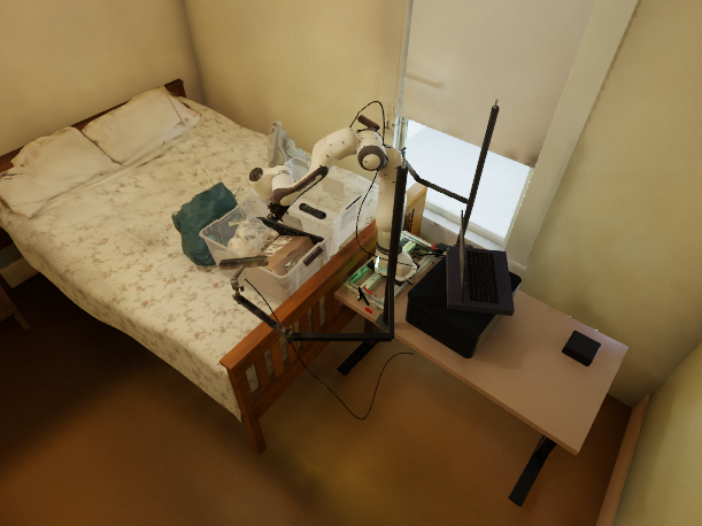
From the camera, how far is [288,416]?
255.4cm

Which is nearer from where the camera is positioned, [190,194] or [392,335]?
[392,335]

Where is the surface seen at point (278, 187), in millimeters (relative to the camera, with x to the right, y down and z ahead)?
(-296, -308, 1849)

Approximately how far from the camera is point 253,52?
3.118 m

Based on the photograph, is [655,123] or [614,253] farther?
[614,253]

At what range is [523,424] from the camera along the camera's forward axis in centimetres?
253.7

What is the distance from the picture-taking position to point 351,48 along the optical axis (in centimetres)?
255.1

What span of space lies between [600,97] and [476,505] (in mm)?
1953

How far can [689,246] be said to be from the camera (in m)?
1.936

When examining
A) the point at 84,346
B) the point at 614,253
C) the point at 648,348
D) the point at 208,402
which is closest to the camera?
the point at 614,253

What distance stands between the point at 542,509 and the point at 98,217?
280.1 centimetres

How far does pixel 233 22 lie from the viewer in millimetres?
3085

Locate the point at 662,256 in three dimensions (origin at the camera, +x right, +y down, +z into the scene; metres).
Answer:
(1.388, -0.029, 2.035)

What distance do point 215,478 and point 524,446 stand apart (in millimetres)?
1640

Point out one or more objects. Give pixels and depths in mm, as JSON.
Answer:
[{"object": "crumpled plastic bag", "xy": [259, 233], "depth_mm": 2210}, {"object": "pillow", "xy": [14, 187], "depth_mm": 2545}]

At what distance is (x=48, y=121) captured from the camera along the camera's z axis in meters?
2.942

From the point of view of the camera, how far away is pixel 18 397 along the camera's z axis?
8.572 feet

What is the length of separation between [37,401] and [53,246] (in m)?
0.937
